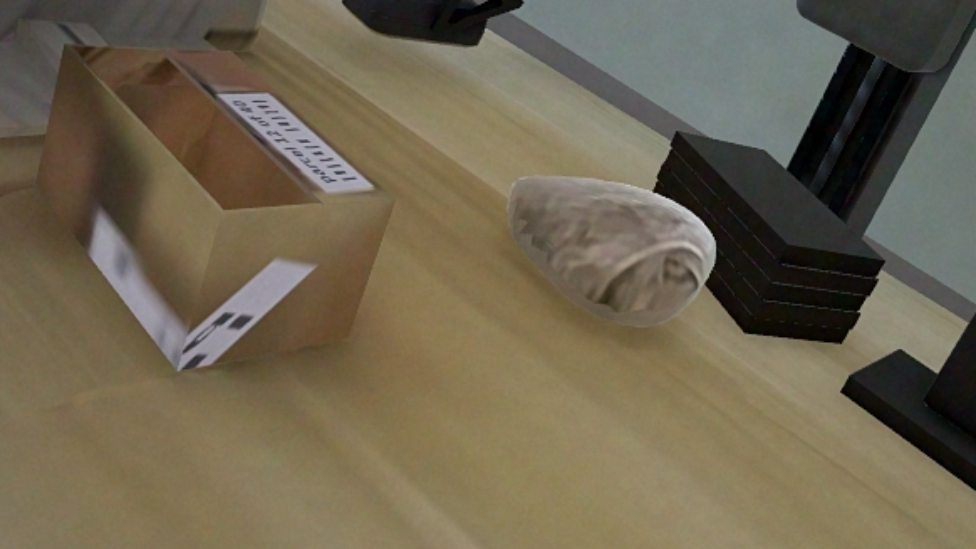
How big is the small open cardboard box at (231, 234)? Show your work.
Actual span ≈ 19.1 cm
Opposite edges: (57, 78), (345, 337)
Apparent span = √((345 − 57)² + (337 − 78)²) = 387 px
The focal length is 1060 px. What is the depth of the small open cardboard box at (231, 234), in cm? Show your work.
Depth = focal length × actual span / apparent span = 1060 × 19.1 / 387 = 52.3 cm
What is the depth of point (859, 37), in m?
1.143
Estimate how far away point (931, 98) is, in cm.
129.8
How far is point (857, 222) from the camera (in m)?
1.342
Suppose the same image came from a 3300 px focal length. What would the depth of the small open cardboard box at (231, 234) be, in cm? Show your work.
Depth = focal length × actual span / apparent span = 3300 × 19.1 / 387 = 162.9 cm
